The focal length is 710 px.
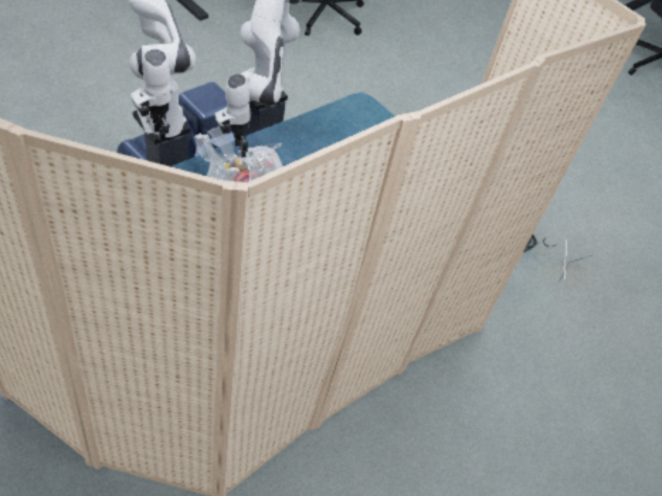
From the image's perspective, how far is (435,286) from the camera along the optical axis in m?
2.76

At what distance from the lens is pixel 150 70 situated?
2352mm

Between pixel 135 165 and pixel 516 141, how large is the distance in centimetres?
127.5

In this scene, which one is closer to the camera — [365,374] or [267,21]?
[267,21]

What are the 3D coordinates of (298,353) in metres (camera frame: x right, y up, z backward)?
(-0.107, -0.346, -2.326)

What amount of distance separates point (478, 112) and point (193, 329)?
98.5 cm

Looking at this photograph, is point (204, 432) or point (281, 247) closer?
point (281, 247)

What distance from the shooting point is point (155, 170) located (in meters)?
1.51

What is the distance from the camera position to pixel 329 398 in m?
2.88

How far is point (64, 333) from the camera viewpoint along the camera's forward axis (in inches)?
82.86

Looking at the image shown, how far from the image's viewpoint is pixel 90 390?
2362mm

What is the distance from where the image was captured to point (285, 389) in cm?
248.3

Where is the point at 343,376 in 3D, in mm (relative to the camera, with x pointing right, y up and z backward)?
(51, -509, -2813)

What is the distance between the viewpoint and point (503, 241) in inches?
112.08

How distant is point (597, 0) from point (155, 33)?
1.59m

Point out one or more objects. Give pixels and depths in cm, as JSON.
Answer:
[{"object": "folding screen", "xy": [399, 230], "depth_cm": 215.0}, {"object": "clear plastic bag", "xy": [221, 173], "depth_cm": 274.1}]

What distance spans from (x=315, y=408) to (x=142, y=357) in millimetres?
989

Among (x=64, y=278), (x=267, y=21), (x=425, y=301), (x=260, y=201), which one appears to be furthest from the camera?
(x=425, y=301)
